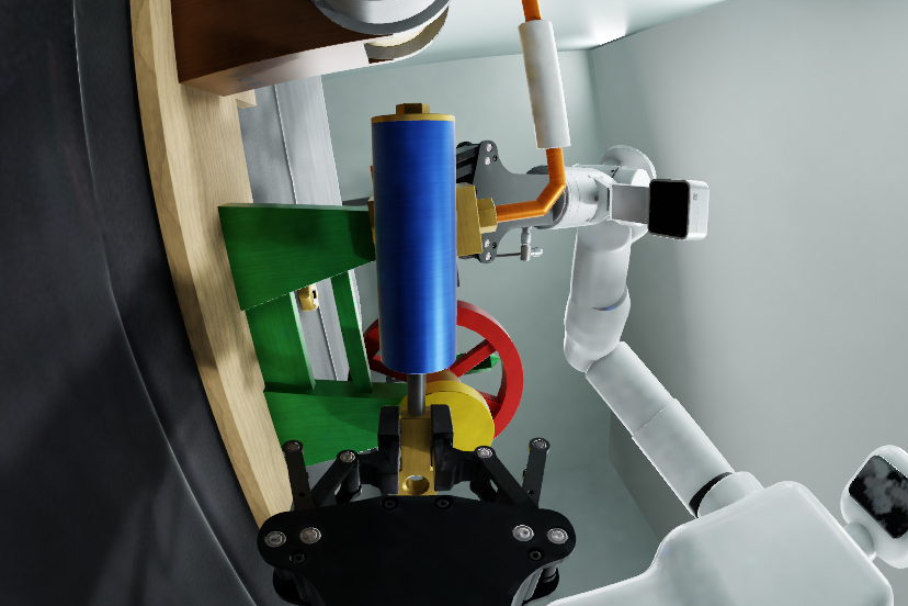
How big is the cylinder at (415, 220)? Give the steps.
Real span ≈ 9.0 cm
Edge pixels: (412, 103), (419, 374)
Span in the image = sqrt((419 - 412)^2 + (374 - 103)^2) = 271 px
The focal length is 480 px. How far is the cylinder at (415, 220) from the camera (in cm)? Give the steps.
Distance from the camera = focal length * real span / span in the image = 480 * 9.0 / 271 = 15.9 cm
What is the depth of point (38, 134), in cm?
10.2
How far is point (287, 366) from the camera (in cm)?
23.2
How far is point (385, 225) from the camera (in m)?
0.15
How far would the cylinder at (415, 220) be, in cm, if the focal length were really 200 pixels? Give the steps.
Distance from the camera = focal length * real span / span in the image = 200 * 9.0 / 271 = 6.6 cm
